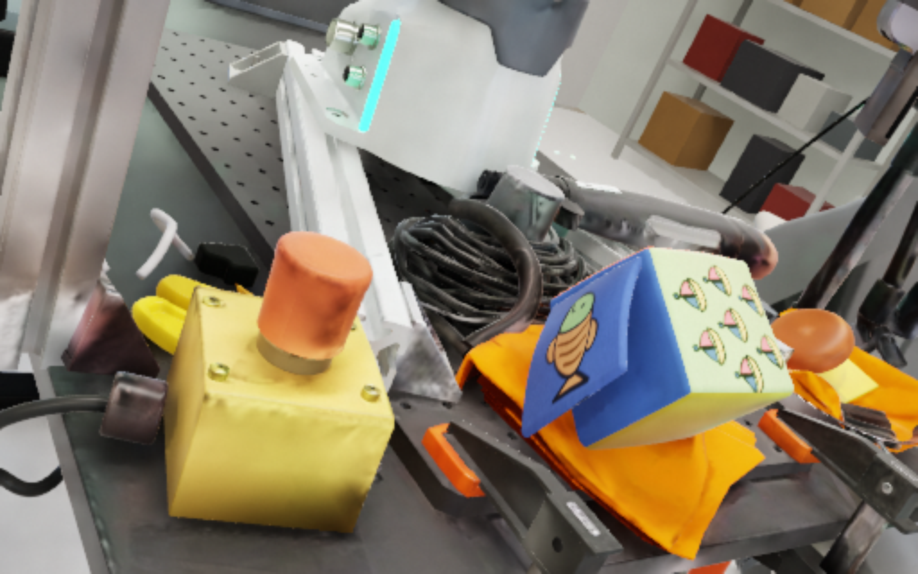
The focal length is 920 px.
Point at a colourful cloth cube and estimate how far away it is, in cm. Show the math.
Pixel: (712, 338)
Endpoints: (523, 398), (761, 306)
Apparent span = √((761 − 523)² + (398 − 306)²) = 255 px
True span ≈ 12.9 cm
Distance = focal length × true span ÷ apparent span = 920 × 12.9 ÷ 255 = 46.5 cm
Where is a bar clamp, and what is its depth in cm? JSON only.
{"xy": [870, 467], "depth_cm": 52.8}
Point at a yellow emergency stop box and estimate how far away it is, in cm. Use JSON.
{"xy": [287, 368], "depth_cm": 34.4}
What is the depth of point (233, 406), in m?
0.322
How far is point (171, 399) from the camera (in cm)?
37.5
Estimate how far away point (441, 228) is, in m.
0.545
